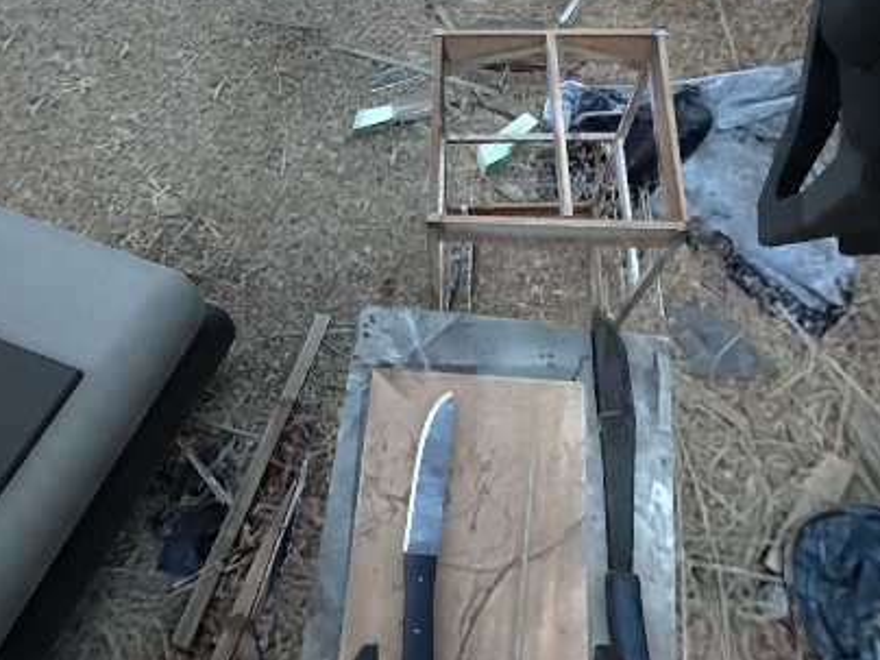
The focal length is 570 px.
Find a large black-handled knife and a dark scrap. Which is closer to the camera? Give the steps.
Large black-handled knife: pixel (630, 637), depth ≈ 46.0 cm
Dark scrap: pixel (179, 515), depth ≈ 65.2 cm
Compare the depths: 46.0 < 65.2
Answer: large black-handled knife
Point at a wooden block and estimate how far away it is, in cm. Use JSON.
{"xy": [495, 414], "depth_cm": 50.4}
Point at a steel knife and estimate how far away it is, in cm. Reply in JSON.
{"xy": [417, 615], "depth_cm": 44.1}
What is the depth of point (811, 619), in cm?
64.2
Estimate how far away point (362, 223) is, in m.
0.867
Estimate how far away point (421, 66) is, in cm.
100.8
